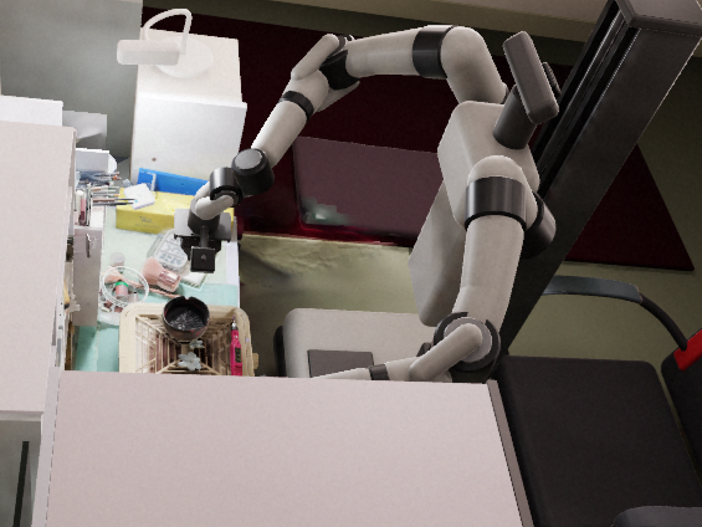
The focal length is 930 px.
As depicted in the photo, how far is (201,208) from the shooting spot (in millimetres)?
1618

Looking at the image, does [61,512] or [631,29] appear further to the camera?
[631,29]

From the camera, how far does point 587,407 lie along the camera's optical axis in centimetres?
226.5

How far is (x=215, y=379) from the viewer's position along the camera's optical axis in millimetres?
999

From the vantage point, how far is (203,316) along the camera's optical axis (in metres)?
1.711

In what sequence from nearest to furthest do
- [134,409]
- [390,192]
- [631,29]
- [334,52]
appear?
[134,409]
[631,29]
[334,52]
[390,192]

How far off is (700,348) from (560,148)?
1.030m

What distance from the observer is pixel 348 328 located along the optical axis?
2.133 m

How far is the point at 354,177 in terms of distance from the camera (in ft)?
8.810

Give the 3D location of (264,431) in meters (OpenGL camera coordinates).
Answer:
(-0.091, -0.176, -0.971)

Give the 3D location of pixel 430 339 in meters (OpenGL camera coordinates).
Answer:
(0.185, -0.178, -2.170)

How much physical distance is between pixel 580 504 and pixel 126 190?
1201 millimetres

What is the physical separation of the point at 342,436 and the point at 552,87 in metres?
0.675

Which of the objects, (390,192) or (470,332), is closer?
(470,332)

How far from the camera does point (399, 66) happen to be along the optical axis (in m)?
1.606

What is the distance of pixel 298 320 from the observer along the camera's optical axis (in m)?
2.118

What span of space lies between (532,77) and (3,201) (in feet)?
2.524

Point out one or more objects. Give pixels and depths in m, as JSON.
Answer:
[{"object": "pink brush", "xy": [168, 282], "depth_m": 1.812}]
